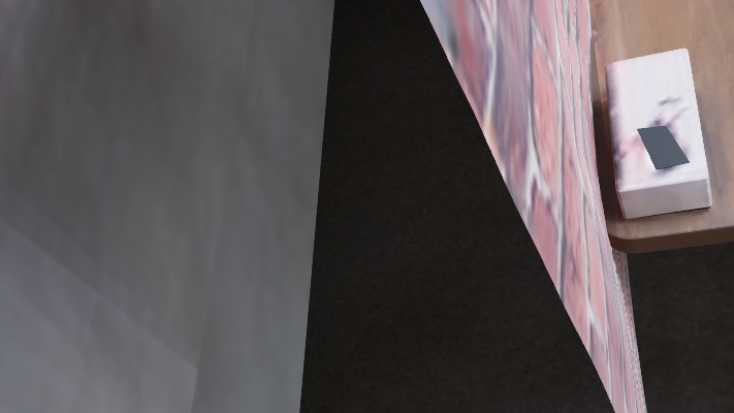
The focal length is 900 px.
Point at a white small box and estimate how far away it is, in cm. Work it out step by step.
Position in the image: (665, 136)
Edges: (611, 140), (700, 127)
Size in the image = √((700 − 611)² + (140 − 127)²) = 90 px
Physical size ≈ 7.2 cm
Distance from the camera = focal length × physical size ÷ size in the image = 900 × 7.2 ÷ 90 = 72.0 cm
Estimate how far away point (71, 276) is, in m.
1.193
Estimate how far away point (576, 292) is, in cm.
51.8
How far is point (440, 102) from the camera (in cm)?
209.4
